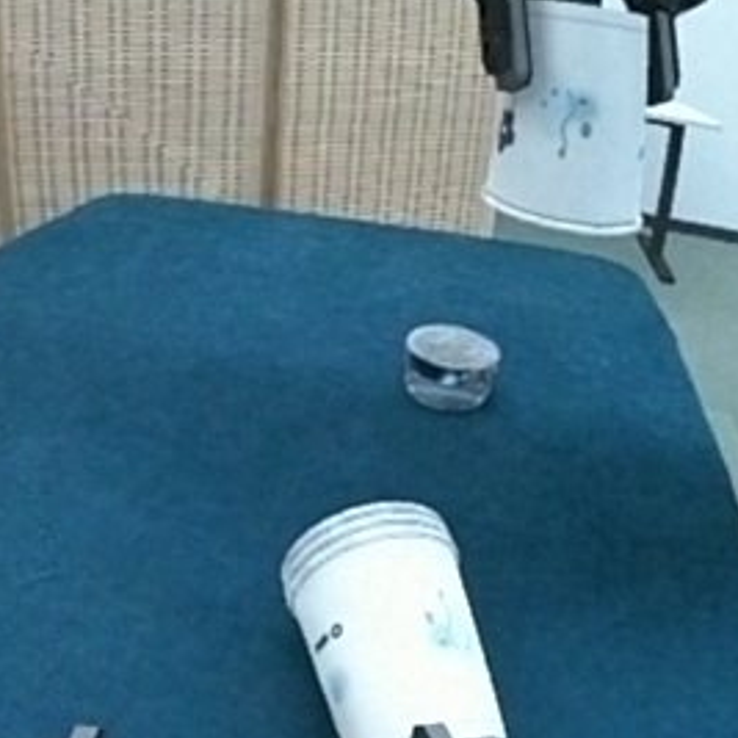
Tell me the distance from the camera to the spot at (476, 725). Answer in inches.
7.8 inches
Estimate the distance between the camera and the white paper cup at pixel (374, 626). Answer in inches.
8.8 inches
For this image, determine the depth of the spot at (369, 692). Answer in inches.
8.2 inches
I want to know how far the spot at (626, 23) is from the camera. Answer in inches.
8.5 inches
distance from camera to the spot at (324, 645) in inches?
9.1 inches
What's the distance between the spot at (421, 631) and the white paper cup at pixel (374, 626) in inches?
0.6 inches
